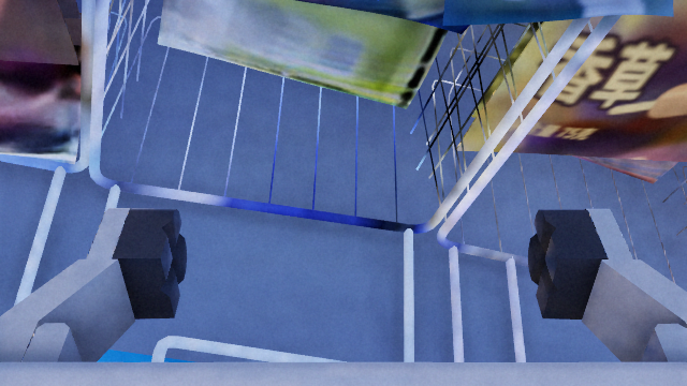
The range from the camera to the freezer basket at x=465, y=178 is 35.4 cm.
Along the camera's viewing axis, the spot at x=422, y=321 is 38.7 cm out.
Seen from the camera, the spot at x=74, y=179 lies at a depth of 38.0 cm.
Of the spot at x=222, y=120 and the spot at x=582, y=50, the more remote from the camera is the spot at x=222, y=120.
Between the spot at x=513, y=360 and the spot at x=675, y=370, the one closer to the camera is the spot at x=675, y=370.
